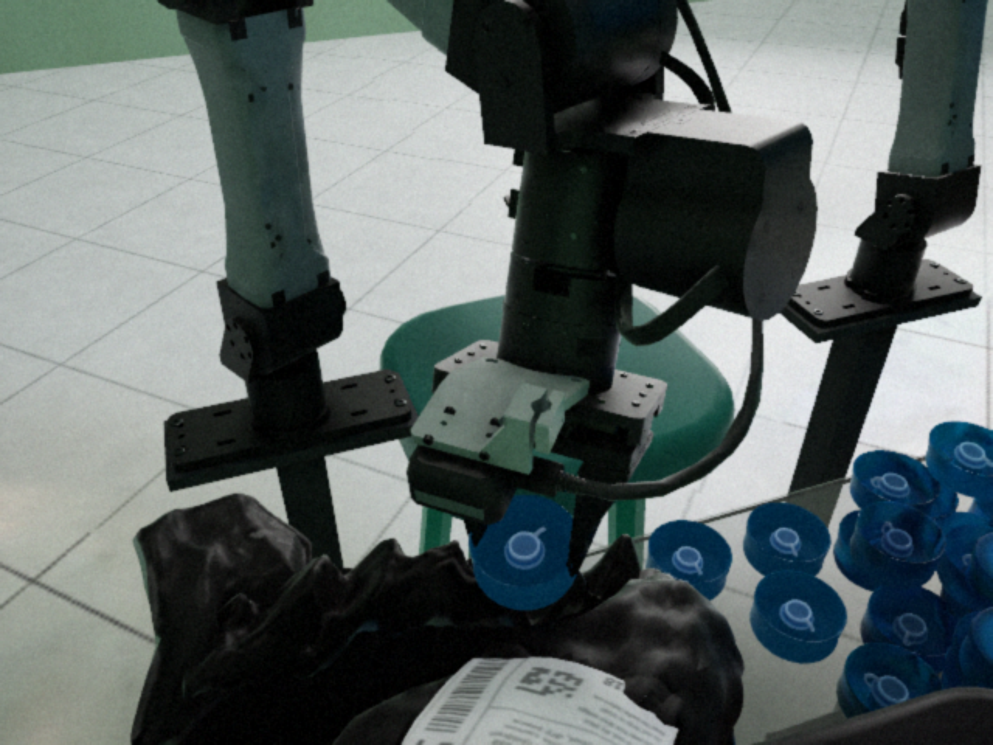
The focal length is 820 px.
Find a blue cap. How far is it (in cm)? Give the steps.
Pixel: (875, 480)
Edges: (852, 477), (939, 486)
Apparent size = sqrt((939 - 852)^2 + (486 - 477)^2) = 87 px
Physical size ≈ 6.1 cm
Depth = focal length * physical size / apparent size = 820 * 6.1 / 87 = 57.5 cm
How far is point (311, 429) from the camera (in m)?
0.678
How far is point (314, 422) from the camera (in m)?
0.678
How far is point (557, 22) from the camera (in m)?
0.296
